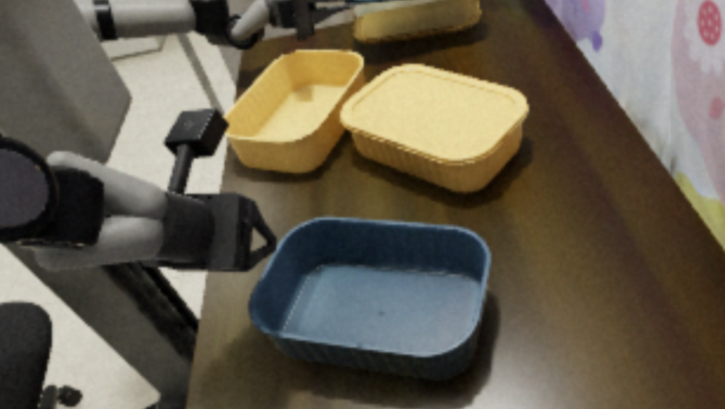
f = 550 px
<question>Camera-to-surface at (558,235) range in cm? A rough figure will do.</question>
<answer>around 64 centimetres</answer>
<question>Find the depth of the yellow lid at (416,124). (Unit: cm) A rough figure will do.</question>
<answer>around 75 centimetres</answer>
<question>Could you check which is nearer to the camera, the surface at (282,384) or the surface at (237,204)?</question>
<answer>the surface at (237,204)</answer>
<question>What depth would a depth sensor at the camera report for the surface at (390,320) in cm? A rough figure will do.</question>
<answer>around 60 centimetres</answer>
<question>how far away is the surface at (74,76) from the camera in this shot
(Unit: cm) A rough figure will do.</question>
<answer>around 69 centimetres</answer>
